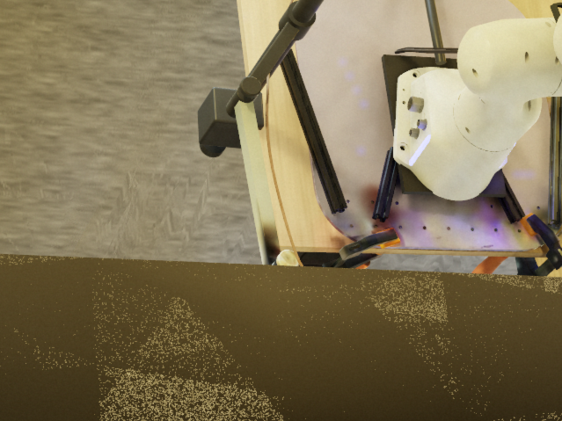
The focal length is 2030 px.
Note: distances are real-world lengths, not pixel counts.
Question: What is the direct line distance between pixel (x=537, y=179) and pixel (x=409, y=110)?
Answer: 0.9 feet

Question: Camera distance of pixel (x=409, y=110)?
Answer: 10.1 feet

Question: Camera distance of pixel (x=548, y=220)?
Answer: 10.4 feet

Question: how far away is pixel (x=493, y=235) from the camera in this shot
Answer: 10.3 feet

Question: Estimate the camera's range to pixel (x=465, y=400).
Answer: 3.5 feet

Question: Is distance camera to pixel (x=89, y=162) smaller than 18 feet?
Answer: yes

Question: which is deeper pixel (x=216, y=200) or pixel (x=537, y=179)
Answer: pixel (x=216, y=200)

